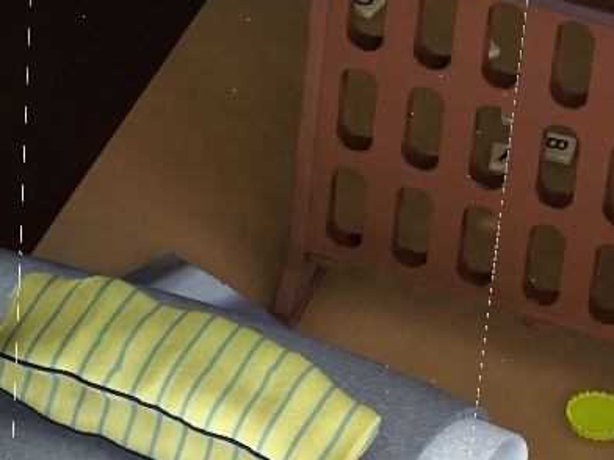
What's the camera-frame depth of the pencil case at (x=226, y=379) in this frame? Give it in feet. 7
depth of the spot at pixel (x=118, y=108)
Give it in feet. 12
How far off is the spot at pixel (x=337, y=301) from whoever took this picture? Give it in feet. 8
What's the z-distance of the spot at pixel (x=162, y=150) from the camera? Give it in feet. 8
